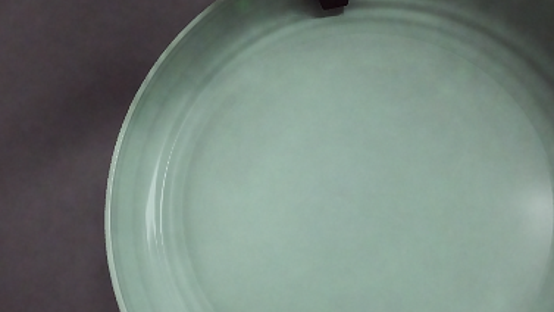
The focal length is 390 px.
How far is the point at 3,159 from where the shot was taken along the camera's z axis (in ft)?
1.152

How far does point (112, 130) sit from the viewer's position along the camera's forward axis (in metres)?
0.325

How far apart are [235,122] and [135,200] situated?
0.059m

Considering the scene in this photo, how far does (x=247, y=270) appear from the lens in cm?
16.4

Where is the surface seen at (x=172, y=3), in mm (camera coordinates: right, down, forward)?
(-95, -135, 344)

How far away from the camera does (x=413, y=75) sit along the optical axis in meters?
0.167

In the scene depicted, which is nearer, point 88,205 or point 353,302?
point 353,302

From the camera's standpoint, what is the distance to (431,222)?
152 millimetres

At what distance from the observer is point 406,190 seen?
15.7cm

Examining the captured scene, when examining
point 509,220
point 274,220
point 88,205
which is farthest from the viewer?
point 88,205

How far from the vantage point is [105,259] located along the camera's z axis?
0.293 m

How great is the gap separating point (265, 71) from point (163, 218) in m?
0.084

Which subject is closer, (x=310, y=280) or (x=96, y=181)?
(x=310, y=280)

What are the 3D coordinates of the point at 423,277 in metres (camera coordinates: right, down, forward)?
(0.054, 0.045, 0.148)

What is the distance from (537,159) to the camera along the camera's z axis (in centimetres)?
14.9

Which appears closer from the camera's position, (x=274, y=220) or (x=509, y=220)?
(x=509, y=220)

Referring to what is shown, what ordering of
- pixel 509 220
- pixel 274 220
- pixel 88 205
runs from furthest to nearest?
pixel 88 205 → pixel 274 220 → pixel 509 220

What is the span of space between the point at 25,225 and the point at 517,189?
0.361 metres

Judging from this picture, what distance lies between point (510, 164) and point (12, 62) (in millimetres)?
443

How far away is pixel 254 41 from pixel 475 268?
0.131 metres

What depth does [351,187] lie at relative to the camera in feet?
0.531

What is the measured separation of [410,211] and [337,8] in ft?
0.305

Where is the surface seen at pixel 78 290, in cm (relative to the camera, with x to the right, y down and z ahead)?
(-16.1, 10.9, 29.1)
